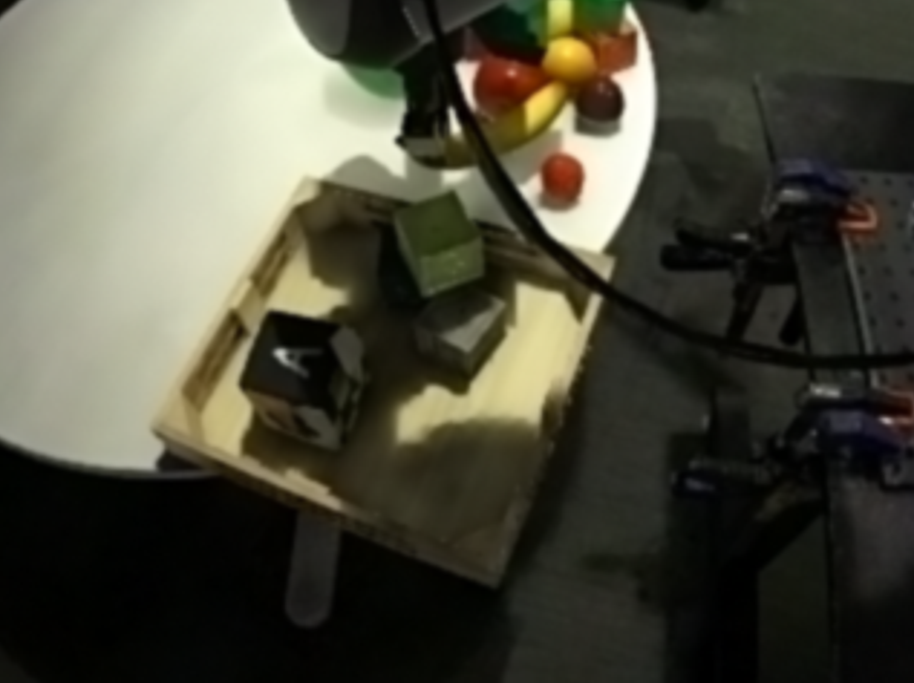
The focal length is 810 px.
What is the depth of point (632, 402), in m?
1.418
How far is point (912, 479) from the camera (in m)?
0.495
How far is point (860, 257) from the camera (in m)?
0.601
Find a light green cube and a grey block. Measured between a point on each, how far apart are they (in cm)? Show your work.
Light green cube: pixel (451, 255), depth ≈ 62.4 cm
Grey block: pixel (482, 327), depth ≈ 63.5 cm
Offset across the image ≈ 6.2 cm
Depth offset = 63.5 − 62.4 = 1.1 cm
Total distance = √(offset across the image² + depth offset²) = √(6.2² + 1.1²) = 6.3 cm
